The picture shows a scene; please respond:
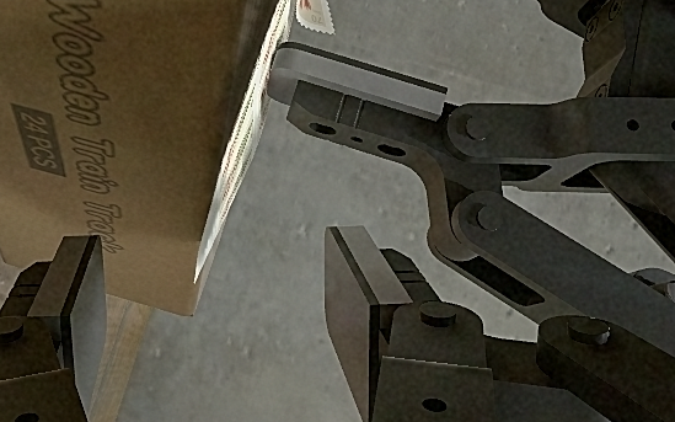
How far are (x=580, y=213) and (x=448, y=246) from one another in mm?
852

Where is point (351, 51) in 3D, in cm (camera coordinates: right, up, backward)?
(1.5, 19.5, -99.3)

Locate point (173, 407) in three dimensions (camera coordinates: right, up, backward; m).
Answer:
(-0.177, -0.210, -0.882)

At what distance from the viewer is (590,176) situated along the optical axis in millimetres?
206

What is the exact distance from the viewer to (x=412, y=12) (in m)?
1.016

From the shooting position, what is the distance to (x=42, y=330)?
112 millimetres

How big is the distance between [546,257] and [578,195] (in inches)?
33.89

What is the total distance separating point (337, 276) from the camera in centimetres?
15.1

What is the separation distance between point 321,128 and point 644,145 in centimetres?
6.6

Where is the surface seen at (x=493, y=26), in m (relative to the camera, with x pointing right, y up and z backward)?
(0.187, 0.228, -1.029)

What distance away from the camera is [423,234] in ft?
3.164

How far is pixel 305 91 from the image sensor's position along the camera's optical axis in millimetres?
179

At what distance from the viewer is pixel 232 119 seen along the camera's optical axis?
168 millimetres

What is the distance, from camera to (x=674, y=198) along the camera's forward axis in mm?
185

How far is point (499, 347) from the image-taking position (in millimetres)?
124
